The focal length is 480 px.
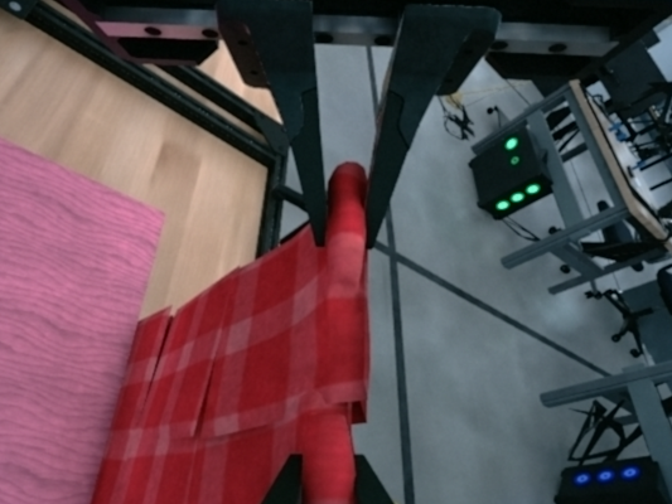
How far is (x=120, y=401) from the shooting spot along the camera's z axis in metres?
0.290

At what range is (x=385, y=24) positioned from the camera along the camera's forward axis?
161 millimetres

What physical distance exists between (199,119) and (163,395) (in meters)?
0.421

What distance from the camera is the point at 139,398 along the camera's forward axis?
0.884ft

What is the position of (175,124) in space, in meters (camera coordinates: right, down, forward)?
(-0.189, -0.151, 0.561)

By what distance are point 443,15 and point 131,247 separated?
27.9 cm

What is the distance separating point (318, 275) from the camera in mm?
171

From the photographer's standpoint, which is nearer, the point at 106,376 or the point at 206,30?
the point at 206,30

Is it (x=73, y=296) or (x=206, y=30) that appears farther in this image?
(x=73, y=296)

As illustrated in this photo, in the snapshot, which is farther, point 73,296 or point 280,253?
point 73,296

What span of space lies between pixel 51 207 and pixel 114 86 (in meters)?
0.264

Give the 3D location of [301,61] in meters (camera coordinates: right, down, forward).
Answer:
(-0.011, -0.059, 0.147)

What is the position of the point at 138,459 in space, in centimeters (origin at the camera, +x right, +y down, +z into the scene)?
(-9.8, 10.2, 23.7)

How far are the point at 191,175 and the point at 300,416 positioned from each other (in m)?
0.446

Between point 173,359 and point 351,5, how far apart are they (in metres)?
0.190

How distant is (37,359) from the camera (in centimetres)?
27.1

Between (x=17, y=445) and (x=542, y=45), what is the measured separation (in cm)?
30.4

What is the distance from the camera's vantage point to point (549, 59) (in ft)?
0.630

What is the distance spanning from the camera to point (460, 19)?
0.138m

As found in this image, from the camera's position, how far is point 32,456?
251 mm

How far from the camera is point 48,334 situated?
28.1 cm

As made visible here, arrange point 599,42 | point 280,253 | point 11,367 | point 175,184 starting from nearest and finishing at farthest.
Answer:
point 599,42
point 280,253
point 11,367
point 175,184

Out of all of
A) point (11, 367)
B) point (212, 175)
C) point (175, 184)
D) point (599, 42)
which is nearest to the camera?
point (599, 42)
